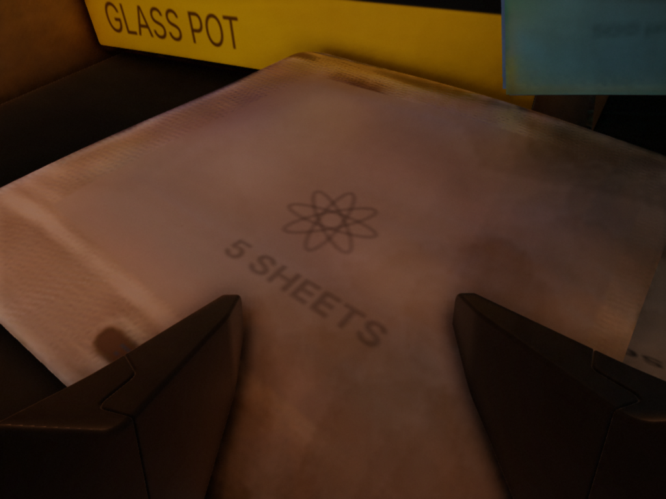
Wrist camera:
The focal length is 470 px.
How far is the point at 374,6 from me, looking through this camera? 8.7 inches
How far is the point at 244,233 from me, looking through this camera? 5.1 inches
How far is the point at 339,295 from me, looking through this camera? 4.5 inches
How far is the point at 644,235 from me, looking through this camera? 5.6 inches
How far is the point at 596,60 from me, looking through this camera? 3.6 inches
How far is the point at 246,450 from me, looking through this camera? 3.5 inches
